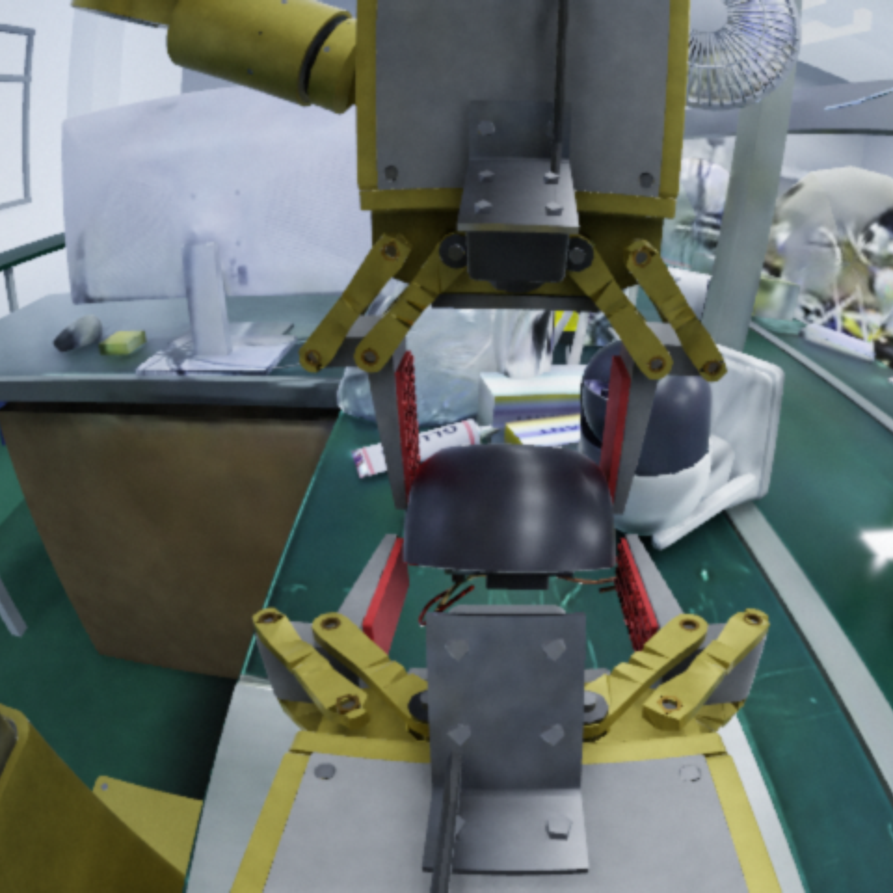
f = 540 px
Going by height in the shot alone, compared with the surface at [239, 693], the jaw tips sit higher.
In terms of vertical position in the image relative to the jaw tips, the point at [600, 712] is further down.
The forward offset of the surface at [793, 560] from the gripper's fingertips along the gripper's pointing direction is 19.6 cm.
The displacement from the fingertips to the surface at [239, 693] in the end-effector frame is 16.8 cm left, 12.5 cm down and 2.5 cm forward.
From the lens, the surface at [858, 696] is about 30.7 cm away.
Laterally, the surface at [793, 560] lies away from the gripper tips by 25.6 cm right.
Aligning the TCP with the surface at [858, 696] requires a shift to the right.
